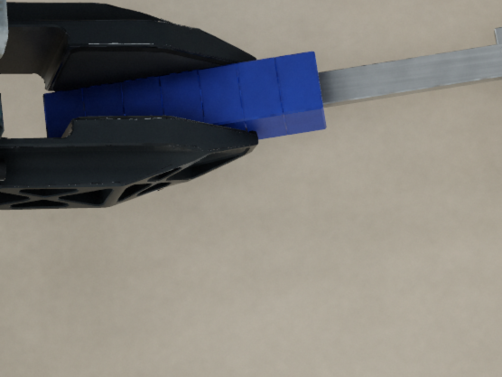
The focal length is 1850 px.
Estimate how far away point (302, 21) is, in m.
0.554
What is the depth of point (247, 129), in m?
0.475
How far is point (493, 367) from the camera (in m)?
0.512
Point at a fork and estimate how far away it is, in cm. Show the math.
Location: (247, 95)
Edges: (308, 51), (320, 130)
Span in the image = √((320 − 308)² + (130 − 51)²) = 80 px
Physical span ≈ 2.2 cm
Distance from the camera = focal length × physical span / span in the image = 1850 × 2.2 / 80 = 50.9 cm
